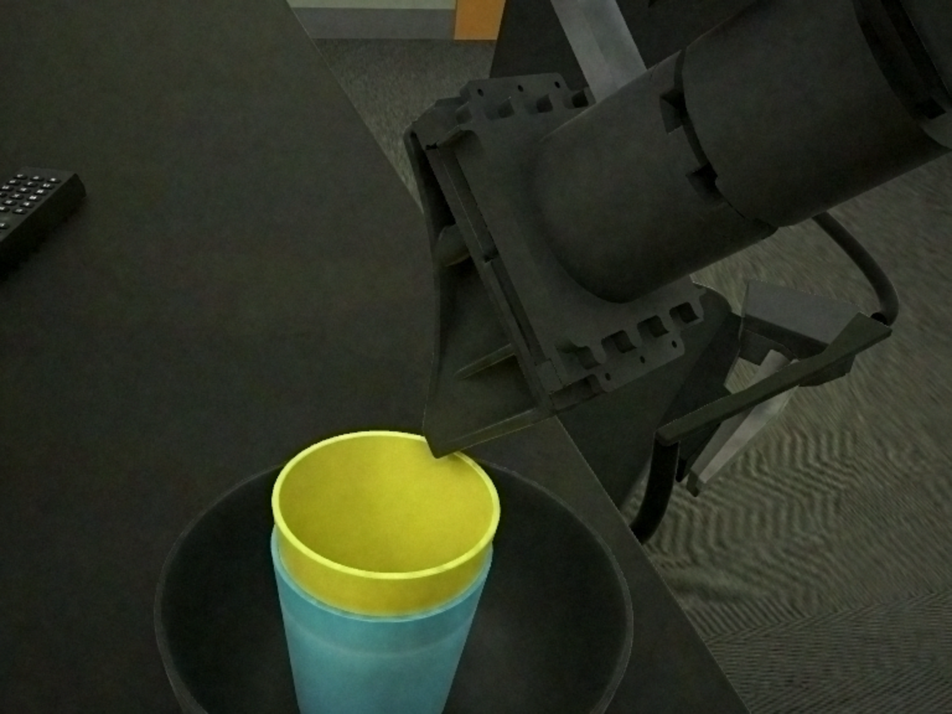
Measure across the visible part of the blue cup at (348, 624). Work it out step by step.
Physical size ≈ 6.5 cm
Edge pixels: (282, 618), (467, 635)
Size in pixels = √((467 - 282)² + (635 - 618)²) = 186 px
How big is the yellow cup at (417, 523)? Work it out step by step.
Physical size ≈ 7.4 cm
Edge pixels: (275, 523), (498, 523)
Size in pixels = 498 - 275 = 223 px
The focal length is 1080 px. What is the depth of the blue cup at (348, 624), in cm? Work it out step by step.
Depth = focal length · physical size / size in pixels = 1080 · 6.5 / 186 = 37.7 cm
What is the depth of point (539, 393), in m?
0.32
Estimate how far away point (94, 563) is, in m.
0.48
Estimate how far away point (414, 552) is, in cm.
42.1
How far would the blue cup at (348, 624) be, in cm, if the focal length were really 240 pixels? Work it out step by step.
Depth = focal length · physical size / size in pixels = 240 · 6.5 / 186 = 8.4 cm
